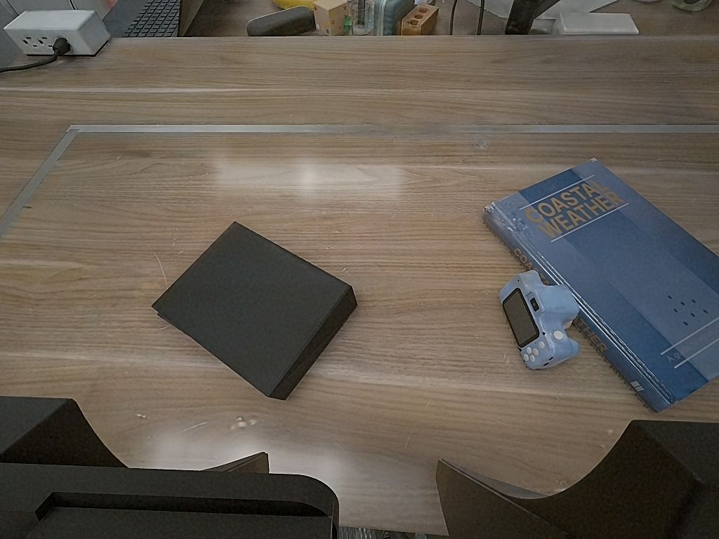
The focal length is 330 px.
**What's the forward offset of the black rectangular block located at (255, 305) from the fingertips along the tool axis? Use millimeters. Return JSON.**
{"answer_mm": 185}

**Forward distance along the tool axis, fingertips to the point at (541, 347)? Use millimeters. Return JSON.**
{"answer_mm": 139}

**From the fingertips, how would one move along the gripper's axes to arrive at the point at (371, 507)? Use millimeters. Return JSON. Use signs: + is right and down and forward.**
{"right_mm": 11, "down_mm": 139, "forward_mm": 77}

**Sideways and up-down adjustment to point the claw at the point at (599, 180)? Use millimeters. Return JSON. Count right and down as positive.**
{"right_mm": 283, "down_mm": -92}

